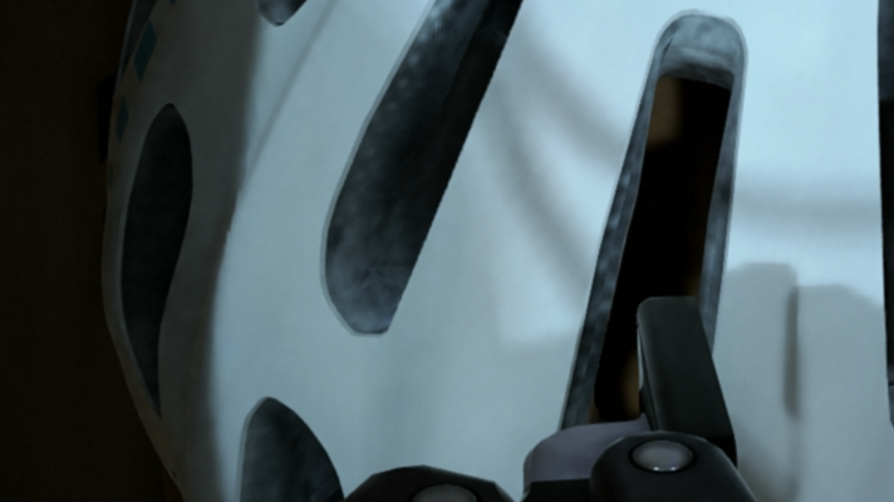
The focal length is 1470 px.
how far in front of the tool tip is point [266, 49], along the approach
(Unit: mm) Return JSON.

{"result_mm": 66}

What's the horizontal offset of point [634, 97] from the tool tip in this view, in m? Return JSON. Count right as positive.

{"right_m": -0.021}

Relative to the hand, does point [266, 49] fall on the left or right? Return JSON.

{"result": "left"}

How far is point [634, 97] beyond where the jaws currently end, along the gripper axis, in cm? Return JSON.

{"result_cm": 4.3}

